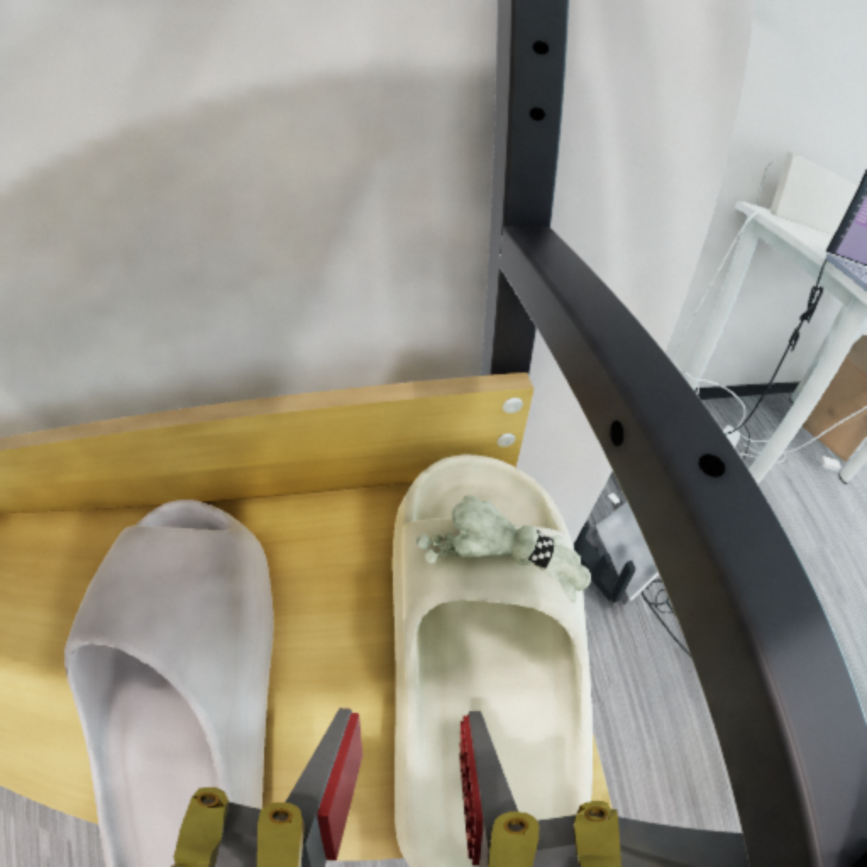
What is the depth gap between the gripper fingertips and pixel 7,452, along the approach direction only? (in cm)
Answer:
About 7.5 cm.
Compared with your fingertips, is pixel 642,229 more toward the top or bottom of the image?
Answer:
Top.
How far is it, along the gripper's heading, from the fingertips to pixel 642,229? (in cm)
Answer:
About 8.9 cm.
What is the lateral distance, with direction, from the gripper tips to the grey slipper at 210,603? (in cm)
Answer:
Left: 10.0 cm.
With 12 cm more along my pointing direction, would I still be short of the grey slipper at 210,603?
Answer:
No.
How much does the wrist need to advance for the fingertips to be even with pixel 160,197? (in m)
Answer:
About 0.034 m.
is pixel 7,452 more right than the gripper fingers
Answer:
No.
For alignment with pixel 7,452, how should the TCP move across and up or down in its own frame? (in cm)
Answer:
Left: 30.6 cm, then up: 10.2 cm.
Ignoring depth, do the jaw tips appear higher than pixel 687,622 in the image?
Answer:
No.
